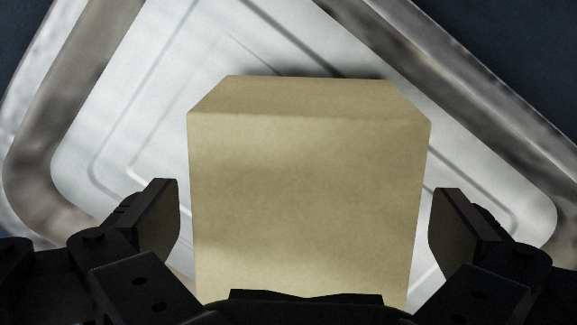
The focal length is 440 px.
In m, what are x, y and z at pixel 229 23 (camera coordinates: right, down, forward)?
(-0.024, -0.057, 0.181)

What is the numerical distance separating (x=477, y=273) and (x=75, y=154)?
0.183 m

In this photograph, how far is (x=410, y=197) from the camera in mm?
131

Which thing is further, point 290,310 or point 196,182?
point 196,182

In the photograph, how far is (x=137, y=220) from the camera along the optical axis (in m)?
0.115

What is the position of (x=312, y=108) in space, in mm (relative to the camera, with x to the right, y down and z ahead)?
(7, -16, 132)

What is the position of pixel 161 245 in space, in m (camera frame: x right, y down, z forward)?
(-0.038, 0.025, 0.132)

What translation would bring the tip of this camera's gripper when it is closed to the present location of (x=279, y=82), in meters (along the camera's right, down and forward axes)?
(-0.009, -0.045, 0.018)

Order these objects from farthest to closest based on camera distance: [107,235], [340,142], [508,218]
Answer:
[508,218] → [340,142] → [107,235]

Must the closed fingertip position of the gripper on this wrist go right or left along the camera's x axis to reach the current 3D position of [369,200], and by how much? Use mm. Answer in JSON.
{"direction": "right", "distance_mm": 19}

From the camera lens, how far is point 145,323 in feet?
0.230

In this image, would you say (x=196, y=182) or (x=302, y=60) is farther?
(x=302, y=60)

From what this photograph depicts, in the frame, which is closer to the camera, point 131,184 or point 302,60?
point 302,60

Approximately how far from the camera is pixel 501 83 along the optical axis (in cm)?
16.7

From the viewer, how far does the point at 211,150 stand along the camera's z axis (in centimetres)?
12.8

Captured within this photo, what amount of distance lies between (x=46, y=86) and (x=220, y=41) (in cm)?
7.1

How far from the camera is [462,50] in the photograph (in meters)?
0.164

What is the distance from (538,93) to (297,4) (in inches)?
4.31

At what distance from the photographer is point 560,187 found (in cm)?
19.0

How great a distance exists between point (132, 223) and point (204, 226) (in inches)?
1.08

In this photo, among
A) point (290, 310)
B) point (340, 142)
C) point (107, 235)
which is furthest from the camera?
point (340, 142)

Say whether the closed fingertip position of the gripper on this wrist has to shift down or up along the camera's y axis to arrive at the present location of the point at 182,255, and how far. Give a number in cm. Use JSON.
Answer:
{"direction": "down", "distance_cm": 3.3}

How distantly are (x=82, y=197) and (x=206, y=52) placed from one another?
0.094 m

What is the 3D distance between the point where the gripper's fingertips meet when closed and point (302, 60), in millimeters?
64

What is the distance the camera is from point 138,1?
177 millimetres

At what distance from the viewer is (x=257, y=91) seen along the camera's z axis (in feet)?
0.506

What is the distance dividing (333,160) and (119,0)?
0.358 ft
